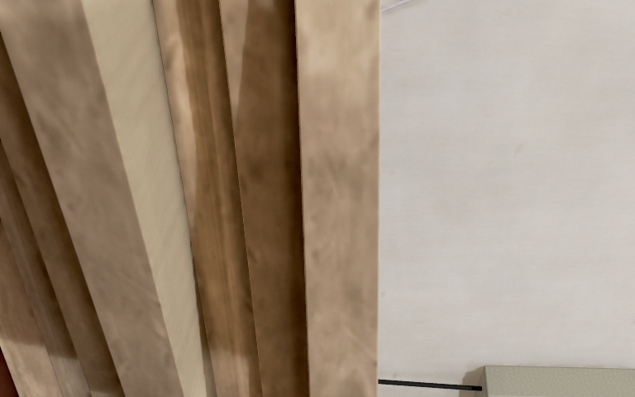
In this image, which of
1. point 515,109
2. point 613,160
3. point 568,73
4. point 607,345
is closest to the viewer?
point 568,73

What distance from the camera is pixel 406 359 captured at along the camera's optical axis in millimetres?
1769

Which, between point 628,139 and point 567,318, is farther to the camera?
point 567,318

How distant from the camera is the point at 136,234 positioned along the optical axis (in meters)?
0.14

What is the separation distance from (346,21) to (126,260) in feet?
0.23

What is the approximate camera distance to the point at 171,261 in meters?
0.16

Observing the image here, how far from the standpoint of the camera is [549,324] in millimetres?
1571

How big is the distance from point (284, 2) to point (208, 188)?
0.180 ft

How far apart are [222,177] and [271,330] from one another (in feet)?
0.15

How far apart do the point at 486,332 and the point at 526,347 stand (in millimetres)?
136

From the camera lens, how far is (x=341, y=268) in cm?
14.7

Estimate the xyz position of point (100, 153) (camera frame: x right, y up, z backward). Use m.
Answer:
(-0.043, 0.009, -0.130)

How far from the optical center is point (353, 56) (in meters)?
0.13

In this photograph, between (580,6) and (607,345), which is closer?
(580,6)

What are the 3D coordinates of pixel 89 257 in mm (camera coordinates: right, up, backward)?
(-51, -13, -146)

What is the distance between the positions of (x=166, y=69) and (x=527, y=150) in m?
1.02

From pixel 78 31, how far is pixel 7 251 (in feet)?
0.32

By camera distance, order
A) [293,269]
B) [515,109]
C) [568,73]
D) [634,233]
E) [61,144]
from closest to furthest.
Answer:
1. [61,144]
2. [293,269]
3. [568,73]
4. [515,109]
5. [634,233]

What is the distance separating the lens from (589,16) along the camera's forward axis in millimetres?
880

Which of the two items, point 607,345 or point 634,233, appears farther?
point 607,345

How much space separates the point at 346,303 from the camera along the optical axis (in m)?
0.15

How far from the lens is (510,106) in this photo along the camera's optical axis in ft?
3.34

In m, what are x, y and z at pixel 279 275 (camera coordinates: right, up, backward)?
(-0.010, -0.020, -0.171)
